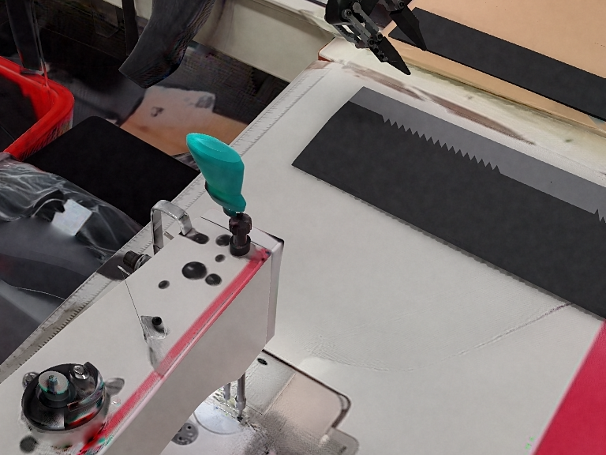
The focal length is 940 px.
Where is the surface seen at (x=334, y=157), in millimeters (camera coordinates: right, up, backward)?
(37, 80, -1076)

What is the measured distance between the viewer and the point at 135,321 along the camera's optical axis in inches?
25.46

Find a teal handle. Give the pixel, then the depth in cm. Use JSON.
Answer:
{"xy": [211, 159], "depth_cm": 62.6}

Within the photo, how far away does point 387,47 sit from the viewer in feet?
3.322

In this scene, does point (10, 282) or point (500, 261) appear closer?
point (500, 261)

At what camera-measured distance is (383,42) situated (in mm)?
1009

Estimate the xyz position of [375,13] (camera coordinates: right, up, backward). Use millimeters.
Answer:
(107, 315, -1375)

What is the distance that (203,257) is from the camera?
0.689 metres

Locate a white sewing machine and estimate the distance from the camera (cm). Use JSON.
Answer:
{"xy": [173, 341], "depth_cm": 63.5}

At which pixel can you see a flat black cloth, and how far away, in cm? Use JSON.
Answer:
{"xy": [558, 251], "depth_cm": 99.6}

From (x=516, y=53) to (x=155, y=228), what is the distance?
0.677 m

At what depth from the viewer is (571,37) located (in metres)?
1.272

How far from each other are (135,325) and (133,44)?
96.1cm

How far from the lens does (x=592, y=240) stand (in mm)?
1004

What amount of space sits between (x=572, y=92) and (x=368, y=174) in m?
0.310

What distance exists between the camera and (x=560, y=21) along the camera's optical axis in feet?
4.257

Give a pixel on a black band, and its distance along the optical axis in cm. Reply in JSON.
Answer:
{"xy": [585, 88], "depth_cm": 118.6}

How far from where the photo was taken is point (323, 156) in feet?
3.532

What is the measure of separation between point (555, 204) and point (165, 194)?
2.165 ft

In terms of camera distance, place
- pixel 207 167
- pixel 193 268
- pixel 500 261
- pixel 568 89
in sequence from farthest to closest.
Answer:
pixel 568 89
pixel 500 261
pixel 193 268
pixel 207 167
